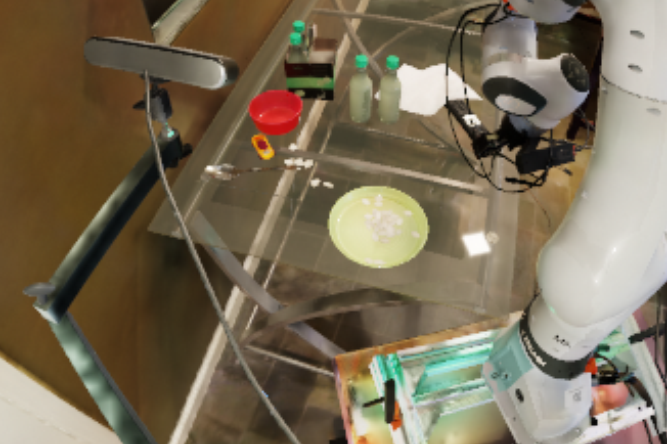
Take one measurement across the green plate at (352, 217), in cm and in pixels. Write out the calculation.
Physical span ≈ 18.5 cm
Edges: (329, 227), (427, 227)
Apparent span = 427 − 329 = 98 px
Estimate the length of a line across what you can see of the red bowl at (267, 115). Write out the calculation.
Physical span ≈ 11.8 cm
Edges: (249, 112), (300, 112)
Apparent span = 300 − 249 = 51 px
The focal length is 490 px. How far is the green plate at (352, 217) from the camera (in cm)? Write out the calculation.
Depth = focal length × physical span / apparent span = 490 × 18.5 / 98 = 92.5 cm
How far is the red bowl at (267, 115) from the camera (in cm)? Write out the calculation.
Depth = focal length × physical span / apparent span = 490 × 11.8 / 51 = 113.4 cm
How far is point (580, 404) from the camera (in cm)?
60.9
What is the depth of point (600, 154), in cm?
38.1
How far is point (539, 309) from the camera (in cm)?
58.5
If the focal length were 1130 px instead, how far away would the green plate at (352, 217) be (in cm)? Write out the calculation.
Depth = focal length × physical span / apparent span = 1130 × 18.5 / 98 = 213.3 cm
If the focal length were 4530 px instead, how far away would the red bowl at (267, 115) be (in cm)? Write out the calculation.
Depth = focal length × physical span / apparent span = 4530 × 11.8 / 51 = 1048.1 cm
